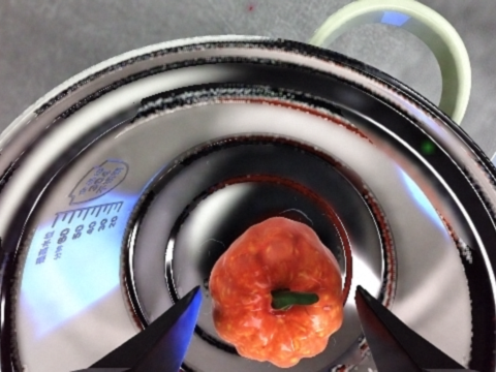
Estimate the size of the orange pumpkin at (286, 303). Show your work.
Physical span ~ 7.2 cm
Edge pixels: (230, 247), (327, 344)
Span in the image = sqrt((327 - 230)**2 + (344 - 247)**2) = 137 px
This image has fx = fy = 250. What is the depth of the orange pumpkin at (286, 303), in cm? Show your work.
Depth = focal length * physical span / span in the image = 250 * 7.2 / 137 = 13.1 cm
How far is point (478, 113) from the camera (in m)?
0.218
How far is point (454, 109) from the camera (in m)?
0.101
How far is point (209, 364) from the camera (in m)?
0.186
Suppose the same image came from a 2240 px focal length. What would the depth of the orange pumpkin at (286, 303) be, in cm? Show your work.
Depth = focal length * physical span / span in the image = 2240 * 7.2 / 137 = 117.7 cm
